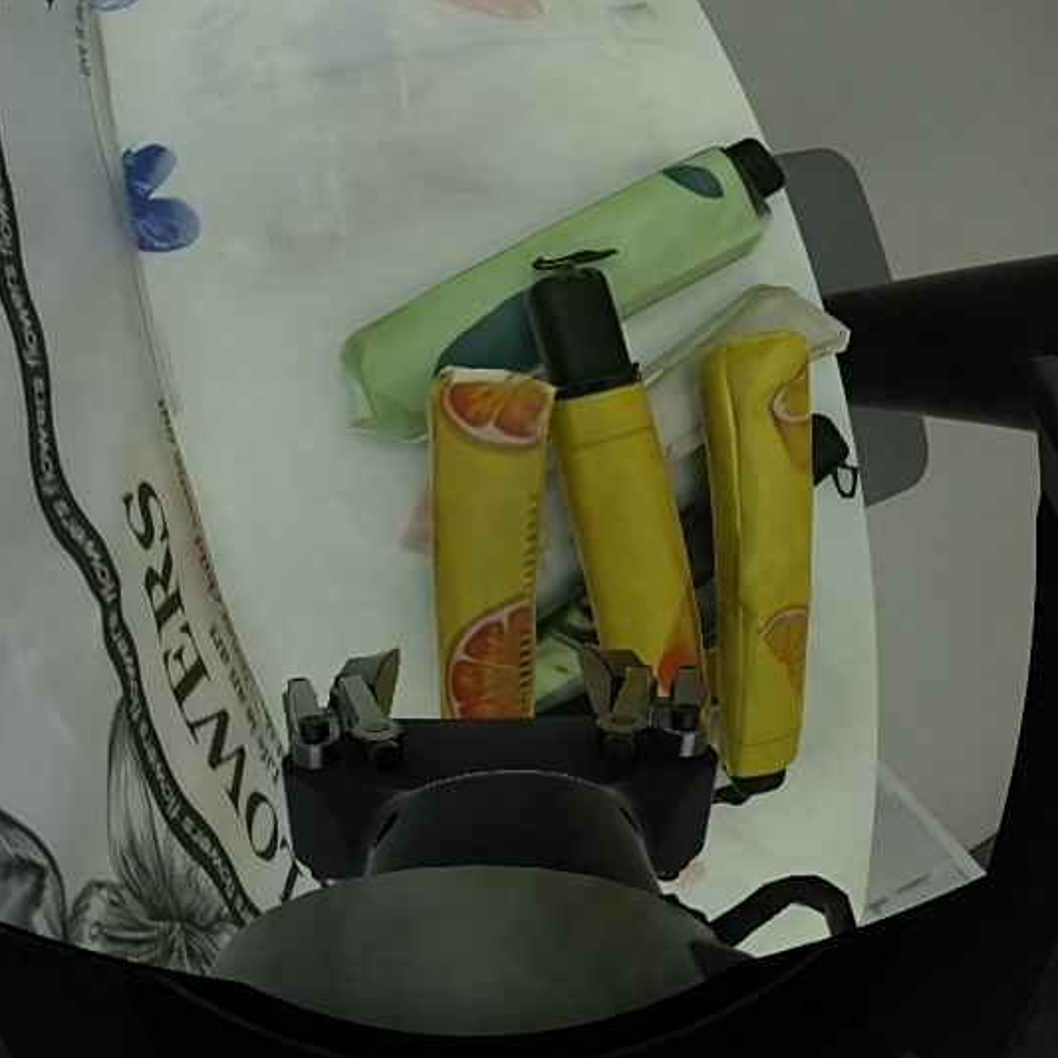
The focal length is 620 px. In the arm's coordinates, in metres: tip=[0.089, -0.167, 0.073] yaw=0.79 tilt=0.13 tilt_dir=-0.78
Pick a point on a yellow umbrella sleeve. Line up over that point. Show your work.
Yellow umbrella sleeve: at (491, 608)
Where the gripper would land: (487, 626)
Gap right in the image ≈ 0.002 m
Gap up in the image ≈ 0.009 m
Image right, in the arm's axes = (cos(yaw), sin(yaw)) = (cos(0.79), sin(0.79)) = (0.704, 0.710)
Image up, in the arm's axes = (-sin(yaw), cos(yaw)) = (-0.710, 0.704)
Move = gap right · image right + gap up · image up = 0.002 · (0.704, 0.710) + 0.009 · (-0.710, 0.704) = (-0.005, 0.008) m
Goal = tip + move = (0.089, -0.167) + (-0.005, 0.008) = (0.084, -0.159) m
Length of the move = √((-0.005)² + 0.008²) = 0.009 m
Lined up already (within 0.02 m)? 0.009 < 0.02, so yes
